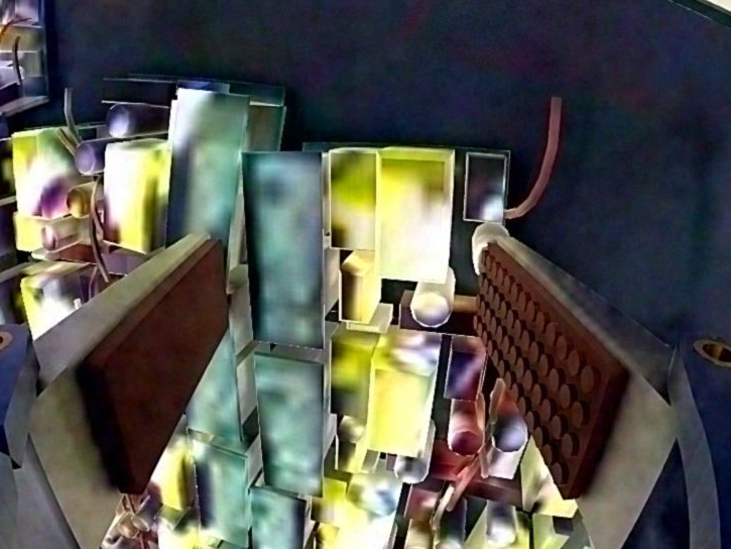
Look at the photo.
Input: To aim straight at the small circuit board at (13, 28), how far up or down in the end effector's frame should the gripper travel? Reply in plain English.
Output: Moving 7.4 cm up aligns it.
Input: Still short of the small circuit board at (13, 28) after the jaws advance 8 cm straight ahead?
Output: no
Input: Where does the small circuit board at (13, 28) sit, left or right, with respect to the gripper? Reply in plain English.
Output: The answer is left.
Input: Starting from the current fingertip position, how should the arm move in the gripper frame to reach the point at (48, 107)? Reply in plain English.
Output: The fingertips need to go 10.6 cm left, 4.6 cm up and 5.3 cm forward.
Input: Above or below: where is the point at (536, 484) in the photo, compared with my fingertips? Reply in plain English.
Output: In the photo, the point at (536, 484) is below the fingertips.
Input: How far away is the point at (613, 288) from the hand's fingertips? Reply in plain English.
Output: My estimate: 7.1 cm.
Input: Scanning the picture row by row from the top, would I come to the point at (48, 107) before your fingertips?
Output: Yes.
